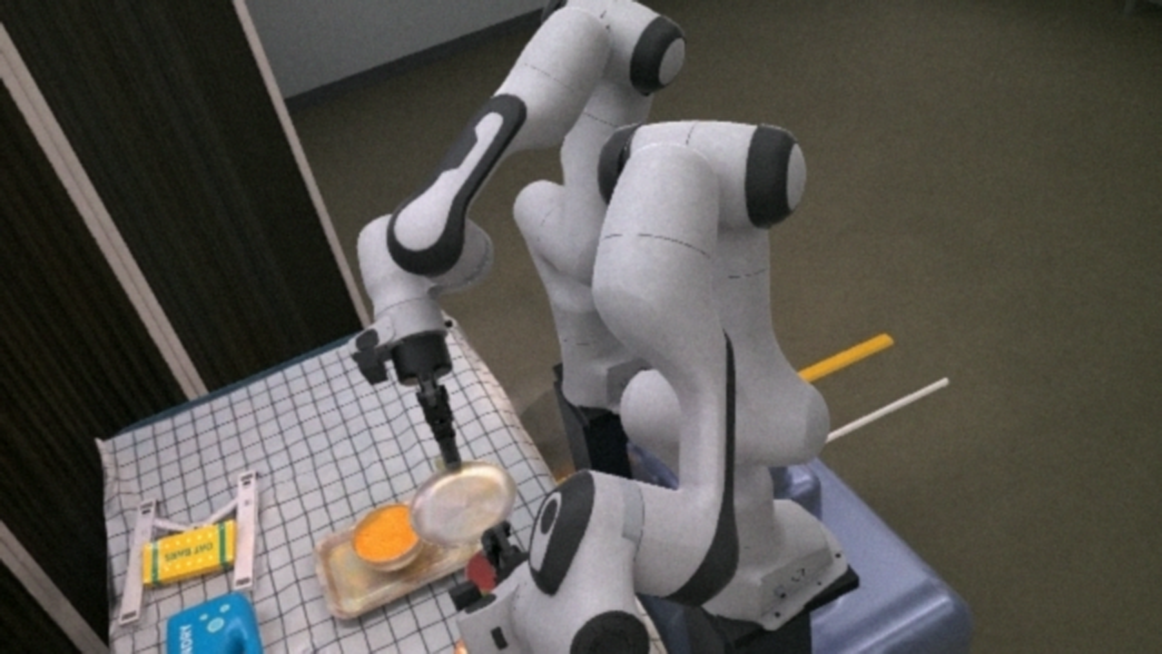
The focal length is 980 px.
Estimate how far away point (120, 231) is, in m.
2.008
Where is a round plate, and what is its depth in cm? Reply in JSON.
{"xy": [469, 496], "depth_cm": 123.8}
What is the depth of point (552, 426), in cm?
268.8
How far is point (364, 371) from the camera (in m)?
1.267
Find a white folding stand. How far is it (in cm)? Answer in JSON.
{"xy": [247, 578], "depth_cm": 158.1}
